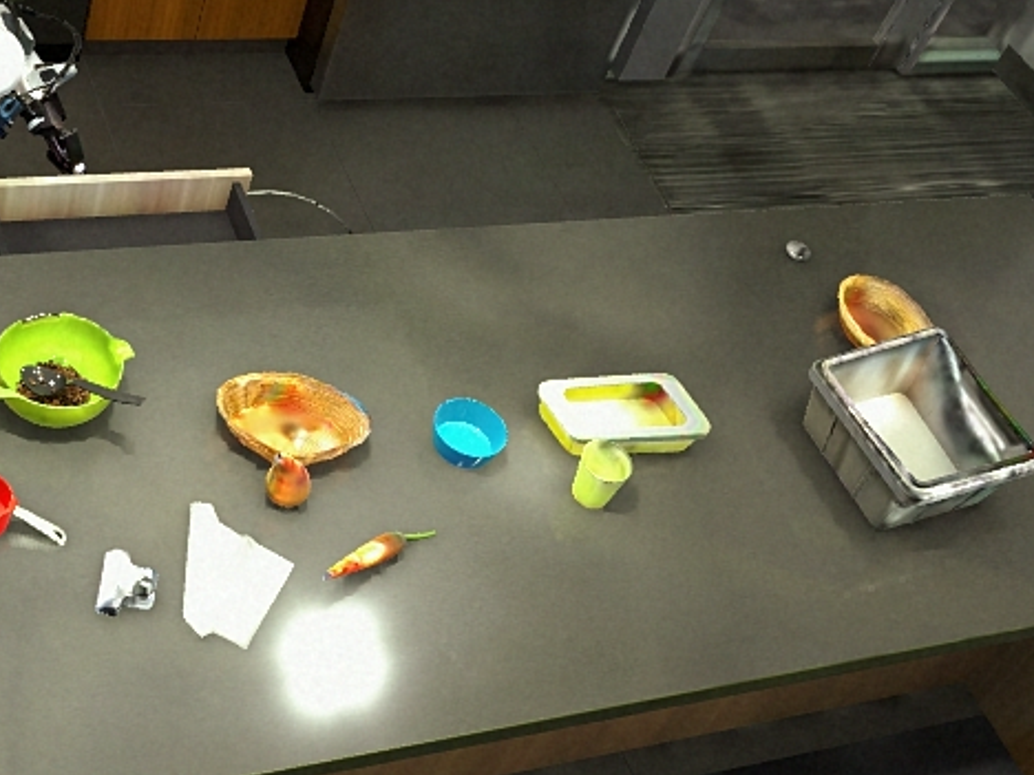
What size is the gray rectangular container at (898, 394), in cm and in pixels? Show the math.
True size ≈ 30.8 cm
Edge pixels: (858, 349), (968, 505)
Size in the image = √((968 − 858)² + (505 − 349)²) = 191 px
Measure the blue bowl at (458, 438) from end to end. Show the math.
True size ≈ 11.5 cm
Edge pixels: (440, 406), (492, 457)
Size in the image = √((492 − 440)² + (457 − 406)²) = 73 px
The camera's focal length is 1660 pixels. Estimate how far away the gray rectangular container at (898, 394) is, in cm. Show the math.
Distance = focal length × true size ÷ size in the image = 1660 × 30.8 ÷ 191 = 267.7 cm
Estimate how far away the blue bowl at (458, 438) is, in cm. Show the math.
Distance = focal length × true size ÷ size in the image = 1660 × 11.5 ÷ 73 = 261.5 cm
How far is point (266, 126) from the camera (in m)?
4.506
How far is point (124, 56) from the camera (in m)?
4.573
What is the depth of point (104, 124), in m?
4.355
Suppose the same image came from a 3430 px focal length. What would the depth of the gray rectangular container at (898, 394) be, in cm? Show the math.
Distance = focal length × true size ÷ size in the image = 3430 × 30.8 ÷ 191 = 553.1 cm
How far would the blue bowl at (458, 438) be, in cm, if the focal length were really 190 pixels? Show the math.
Distance = focal length × true size ÷ size in the image = 190 × 11.5 ÷ 73 = 29.9 cm
